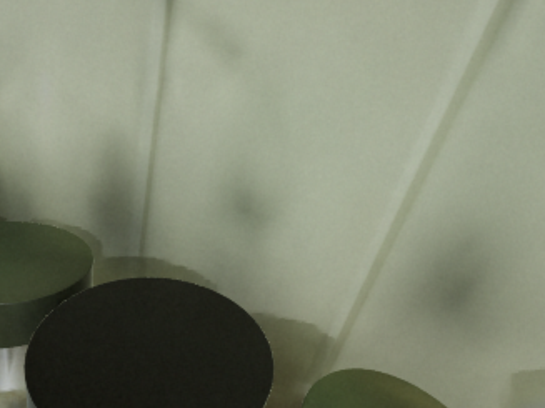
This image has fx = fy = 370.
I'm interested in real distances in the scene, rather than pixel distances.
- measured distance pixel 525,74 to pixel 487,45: 1.1 cm
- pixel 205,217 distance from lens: 12.9 cm
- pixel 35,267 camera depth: 9.2 cm
